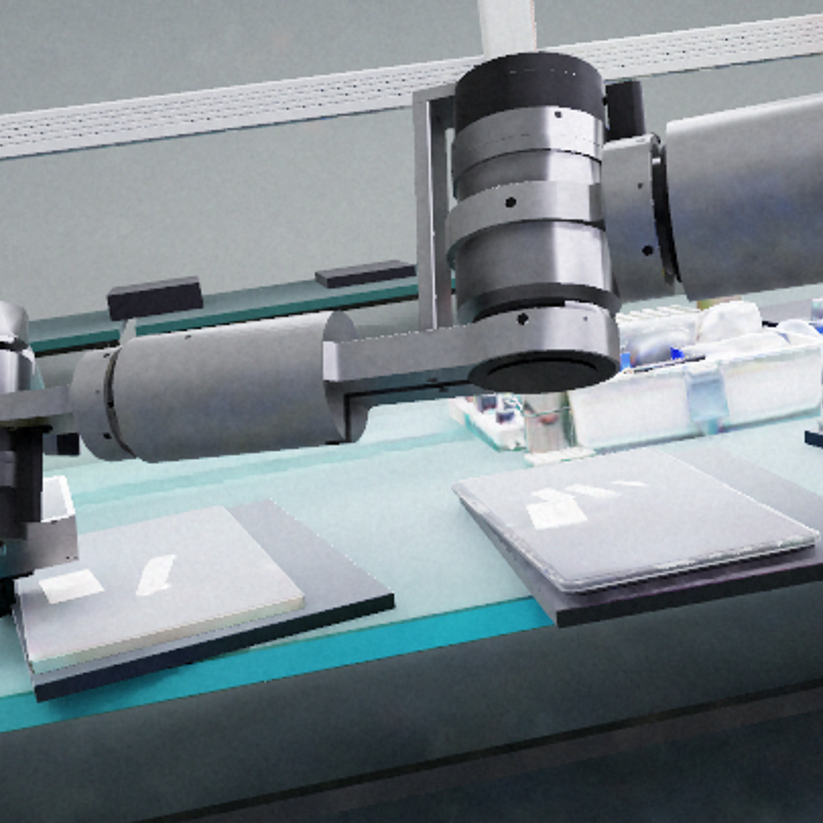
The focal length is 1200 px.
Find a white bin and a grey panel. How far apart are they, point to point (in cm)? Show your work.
White bin: pixel (641, 409), depth ≈ 147.3 cm
Grey panel: pixel (153, 557), depth ≈ 120.6 cm
Difference in the image plane ≈ 56.9 cm
Depth difference = 147.3 - 120.6 = 26.7 cm
Straight-line distance = √(difference in the image plane² + depth difference²) = √(56.9² + 26.7²) = 62.9 cm
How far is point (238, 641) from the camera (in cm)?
100.6
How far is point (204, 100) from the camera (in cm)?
132.8
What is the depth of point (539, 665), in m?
2.721
